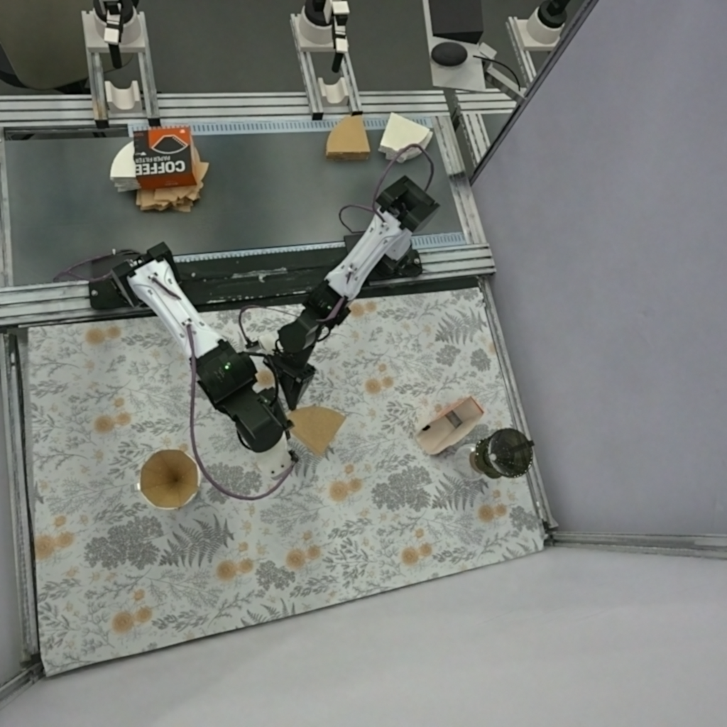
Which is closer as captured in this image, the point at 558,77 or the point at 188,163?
the point at 558,77

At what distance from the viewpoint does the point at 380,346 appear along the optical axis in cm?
138.3

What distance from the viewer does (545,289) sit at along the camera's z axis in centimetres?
130.6

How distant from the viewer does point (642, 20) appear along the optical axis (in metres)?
0.930

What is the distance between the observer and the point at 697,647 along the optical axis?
21.69 inches

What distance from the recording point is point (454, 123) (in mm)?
1752

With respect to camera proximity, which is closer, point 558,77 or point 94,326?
point 558,77

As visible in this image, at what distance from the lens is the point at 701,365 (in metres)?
0.909

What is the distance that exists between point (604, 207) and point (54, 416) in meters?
1.221

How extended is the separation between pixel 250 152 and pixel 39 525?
102.3 cm

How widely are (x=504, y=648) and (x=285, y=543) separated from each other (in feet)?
2.081

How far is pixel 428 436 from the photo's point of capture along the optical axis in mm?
1341

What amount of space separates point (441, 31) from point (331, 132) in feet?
1.250

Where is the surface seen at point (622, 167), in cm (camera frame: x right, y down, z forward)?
(48.3, -36.6, 101.8)

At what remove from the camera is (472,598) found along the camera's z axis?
98.3 cm

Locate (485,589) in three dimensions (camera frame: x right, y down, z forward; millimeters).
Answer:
(232, 429, 1035)
